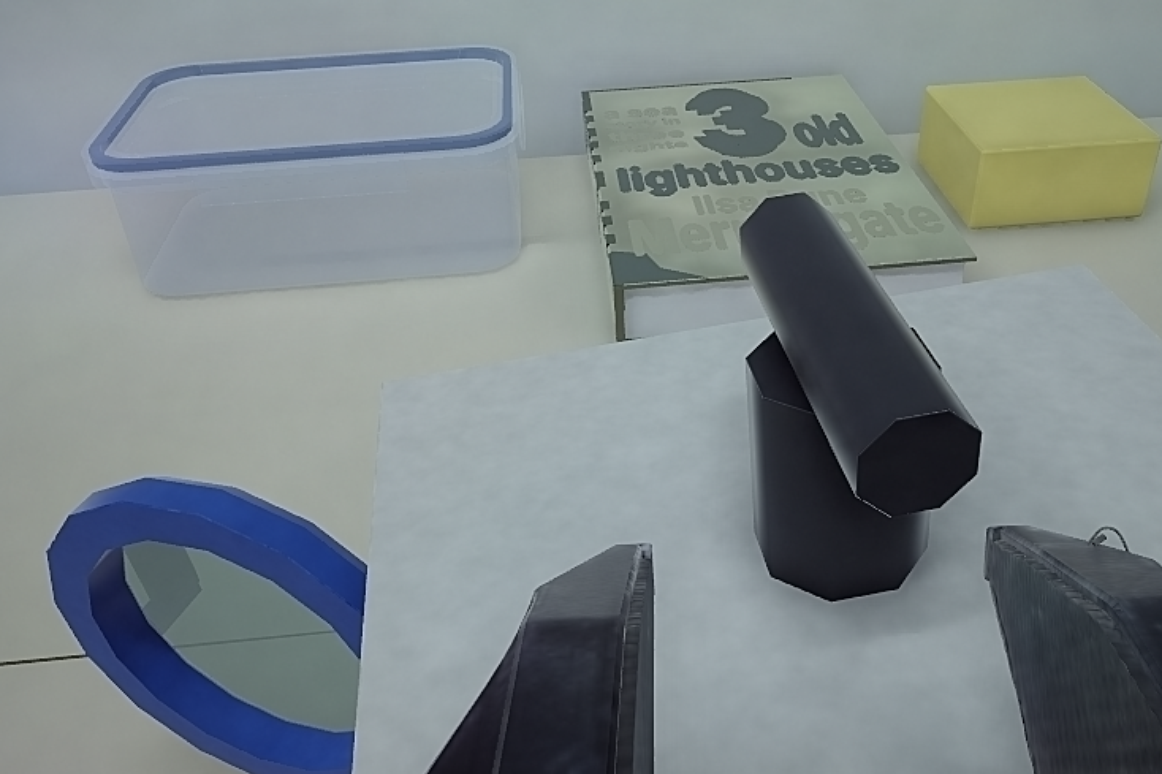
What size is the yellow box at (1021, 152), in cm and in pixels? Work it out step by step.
Real size: about 13.3 cm
Endpoints: (918, 159), (1161, 143)
Size in the image = sqrt((1161 - 918)^2 + (159 - 143)^2) = 244 px
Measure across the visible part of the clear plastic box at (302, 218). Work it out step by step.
Real size: about 19.1 cm
Endpoints: (126, 236), (520, 197)
Size in the image = sqrt((520 - 126)^2 + (236 - 197)^2) = 396 px
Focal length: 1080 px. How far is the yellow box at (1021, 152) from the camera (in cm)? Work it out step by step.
Depth = focal length * real size / size in the image = 1080 * 13.3 / 244 = 58.9 cm
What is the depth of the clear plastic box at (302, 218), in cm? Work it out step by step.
Depth = focal length * real size / size in the image = 1080 * 19.1 / 396 = 52.1 cm
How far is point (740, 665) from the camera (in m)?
0.133
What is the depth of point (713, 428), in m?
0.172
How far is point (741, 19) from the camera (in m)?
0.681
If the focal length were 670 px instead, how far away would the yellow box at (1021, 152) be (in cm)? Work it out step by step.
Depth = focal length * real size / size in the image = 670 * 13.3 / 244 = 36.5 cm
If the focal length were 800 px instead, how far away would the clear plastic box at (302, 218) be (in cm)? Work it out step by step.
Depth = focal length * real size / size in the image = 800 * 19.1 / 396 = 38.6 cm
